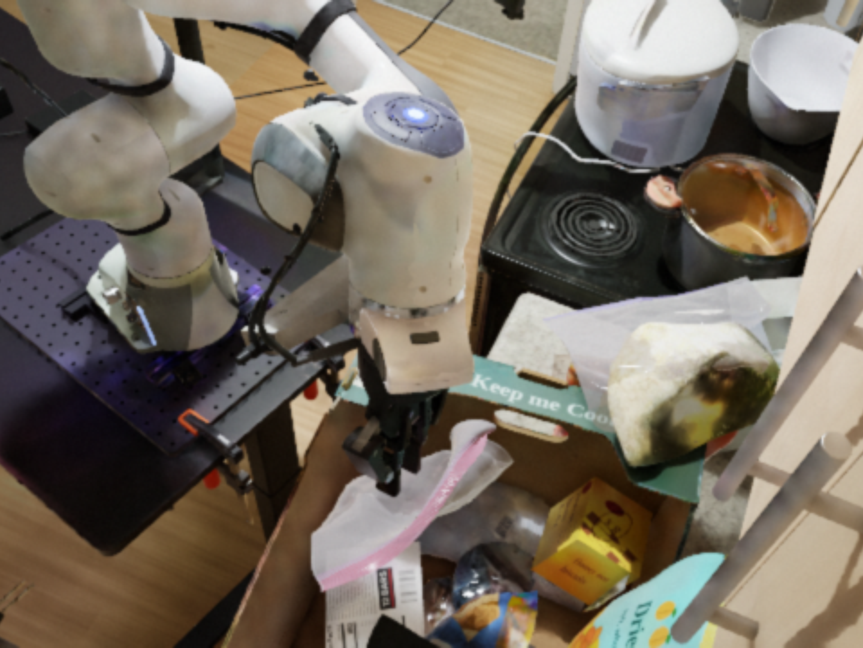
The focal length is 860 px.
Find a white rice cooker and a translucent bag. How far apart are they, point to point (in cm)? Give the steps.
White rice cooker: at (639, 45), depth ≈ 138.5 cm
Translucent bag: at (662, 404), depth ≈ 89.6 cm
Offset across the image ≈ 53.0 cm
Depth offset = 138.5 - 89.6 = 48.9 cm
Distance = √(offset across the image² + depth offset²) = √(53.0² + 48.9²) = 72.1 cm
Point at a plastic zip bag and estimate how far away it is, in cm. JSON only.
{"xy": [353, 539], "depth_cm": 89.8}
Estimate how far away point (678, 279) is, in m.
1.406
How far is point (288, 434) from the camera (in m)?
1.455
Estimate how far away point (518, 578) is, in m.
1.081
